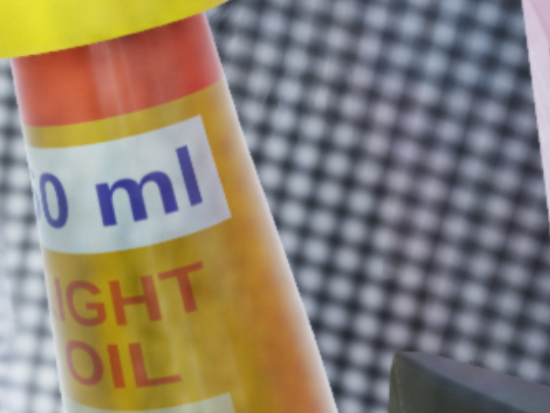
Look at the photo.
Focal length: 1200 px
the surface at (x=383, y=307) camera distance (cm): 16.8
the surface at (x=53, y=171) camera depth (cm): 10.1
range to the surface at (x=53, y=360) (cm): 17.2
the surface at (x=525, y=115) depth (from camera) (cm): 15.8
